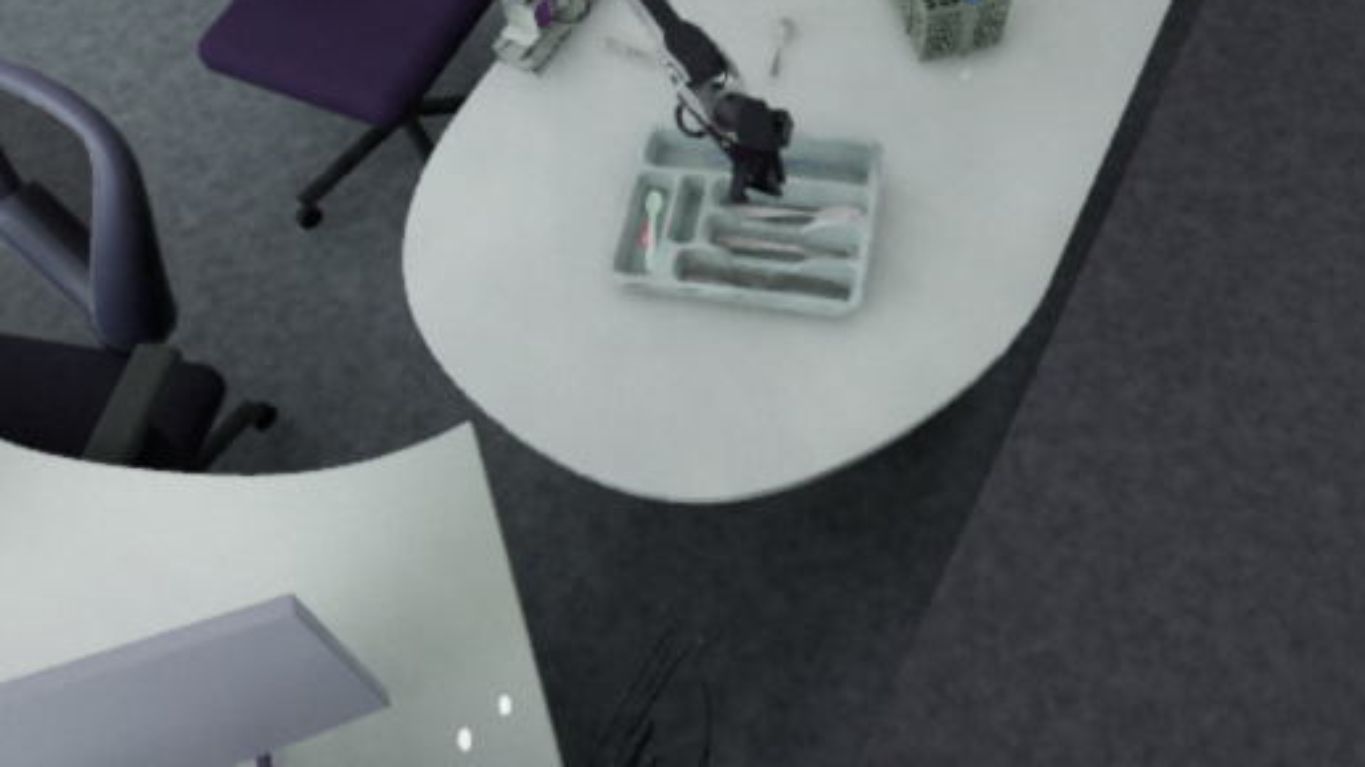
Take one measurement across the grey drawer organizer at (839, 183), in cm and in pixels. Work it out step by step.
Real size ~ 36.2 cm
Edges: (627, 197), (872, 231)
Apparent size = sqrt((872 - 627)**2 + (231 - 197)**2) = 247 px
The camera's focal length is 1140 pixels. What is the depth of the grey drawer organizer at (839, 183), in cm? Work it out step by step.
Distance from the camera = focal length * real size / apparent size = 1140 * 36.2 / 247 = 167.1 cm
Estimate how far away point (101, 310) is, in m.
1.682
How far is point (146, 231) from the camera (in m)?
1.580
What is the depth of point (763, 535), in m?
2.212
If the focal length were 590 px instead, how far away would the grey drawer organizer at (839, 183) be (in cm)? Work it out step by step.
Distance from the camera = focal length * real size / apparent size = 590 * 36.2 / 247 = 86.5 cm
